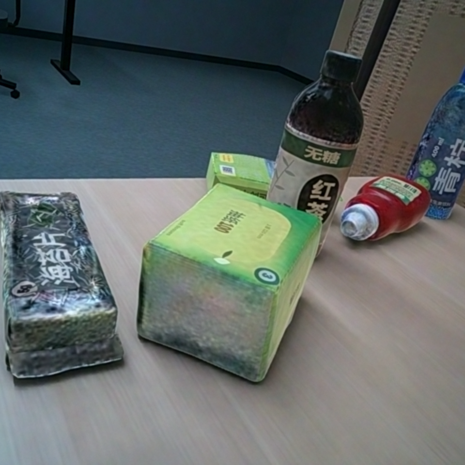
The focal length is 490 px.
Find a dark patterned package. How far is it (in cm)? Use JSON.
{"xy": [40, 331], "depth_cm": 27.7}
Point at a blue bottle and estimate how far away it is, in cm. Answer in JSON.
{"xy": [455, 117], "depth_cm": 62.2}
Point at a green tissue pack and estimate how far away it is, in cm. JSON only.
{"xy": [246, 302], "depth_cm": 28.8}
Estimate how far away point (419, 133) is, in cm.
115.4
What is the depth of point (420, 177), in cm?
66.3
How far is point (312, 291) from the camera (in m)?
0.433
